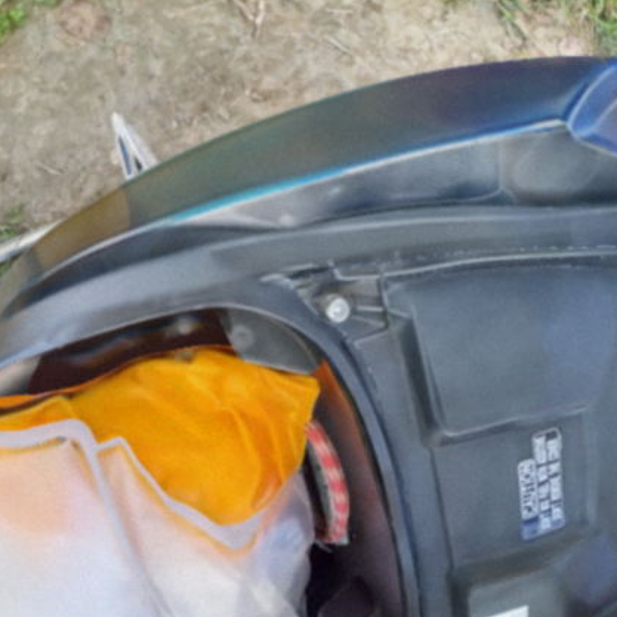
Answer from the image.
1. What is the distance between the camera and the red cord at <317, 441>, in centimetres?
The depth is 30.0 centimetres.
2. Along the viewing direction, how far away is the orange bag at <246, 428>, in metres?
Looks like 0.288 metres.
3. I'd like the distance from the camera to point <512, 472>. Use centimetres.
Around 26.3 centimetres.
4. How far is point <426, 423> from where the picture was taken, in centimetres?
Roughly 26.2 centimetres.
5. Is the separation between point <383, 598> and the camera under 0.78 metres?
yes
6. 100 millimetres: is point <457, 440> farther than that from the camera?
yes
